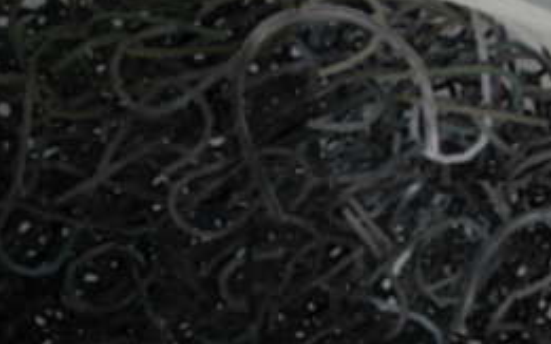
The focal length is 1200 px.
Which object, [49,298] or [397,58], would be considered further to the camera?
[49,298]

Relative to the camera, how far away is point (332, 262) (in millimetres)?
113

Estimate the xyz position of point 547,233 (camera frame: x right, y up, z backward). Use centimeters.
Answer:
(2.3, -0.5, -10.3)

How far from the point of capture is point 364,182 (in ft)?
0.32

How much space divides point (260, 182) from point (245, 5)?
0.02m

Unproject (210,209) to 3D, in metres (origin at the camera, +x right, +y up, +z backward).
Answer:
(-0.006, -0.004, -0.113)

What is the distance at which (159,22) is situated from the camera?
3.63 inches

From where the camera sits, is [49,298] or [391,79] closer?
[391,79]

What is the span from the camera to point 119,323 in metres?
0.11

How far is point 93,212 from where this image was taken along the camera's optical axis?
0.11 meters

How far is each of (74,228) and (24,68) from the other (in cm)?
1.6

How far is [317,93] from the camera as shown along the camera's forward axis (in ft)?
0.31

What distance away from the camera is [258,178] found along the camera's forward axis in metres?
0.10

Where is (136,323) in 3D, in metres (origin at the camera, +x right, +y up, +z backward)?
(-0.013, -0.014, -0.109)

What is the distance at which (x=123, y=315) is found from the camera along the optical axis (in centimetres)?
11.3

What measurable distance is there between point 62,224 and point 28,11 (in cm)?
1.9

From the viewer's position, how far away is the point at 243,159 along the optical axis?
0.313 ft
